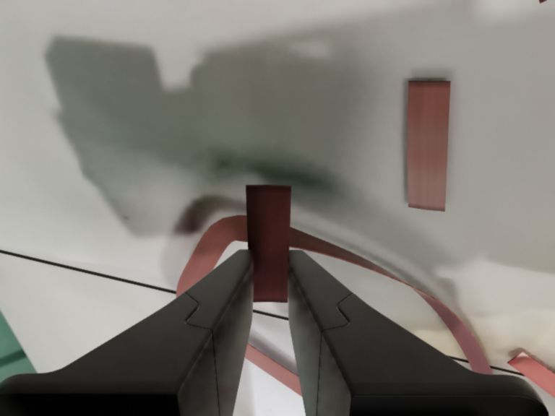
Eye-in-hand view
Tell me the distance from the viewpoint to the long pinkish-red strip seen at (472, 350).
The long pinkish-red strip seen at (472, 350) is at a depth of 215 mm.
Could you figure out which of the point at (420, 90) and the point at (467, 353) is farther away?
Of the point at (420, 90) and the point at (467, 353), the more remote from the camera is the point at (467, 353).
which of the point at (17, 11) and the point at (215, 326) does the camera see from farther away
Of the pair the point at (17, 11) and the point at (215, 326), the one farther out is the point at (17, 11).
